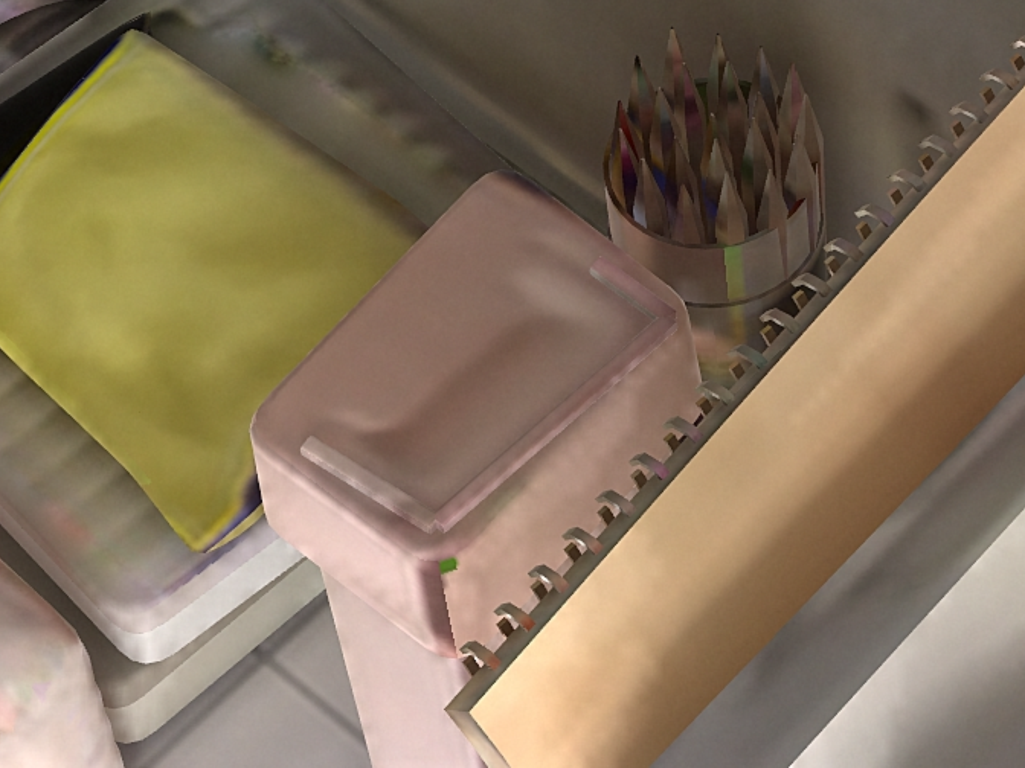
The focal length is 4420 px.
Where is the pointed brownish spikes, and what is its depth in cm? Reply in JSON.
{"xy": [687, 182], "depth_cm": 89.3}
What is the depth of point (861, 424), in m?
0.71
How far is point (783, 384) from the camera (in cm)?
70.8
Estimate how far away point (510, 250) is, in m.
0.87
